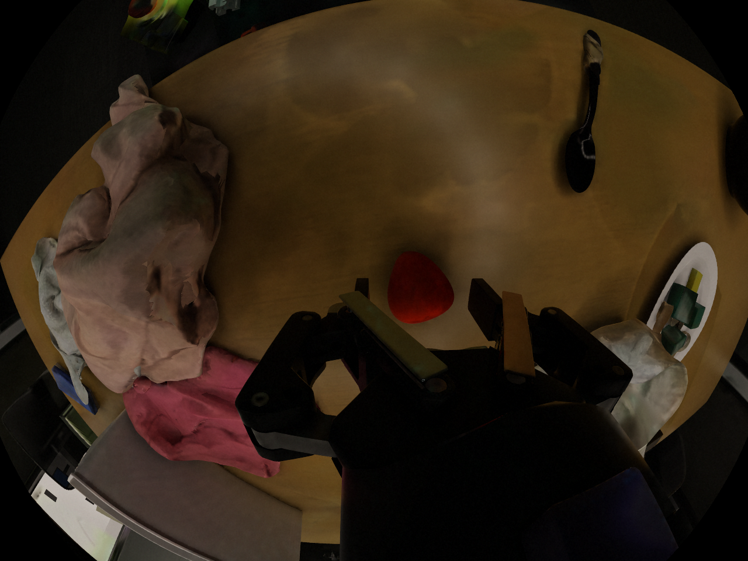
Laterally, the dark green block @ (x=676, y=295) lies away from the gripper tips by 0.334 m right.
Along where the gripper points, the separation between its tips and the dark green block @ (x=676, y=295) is 0.009 m.
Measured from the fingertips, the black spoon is 0.176 m away.
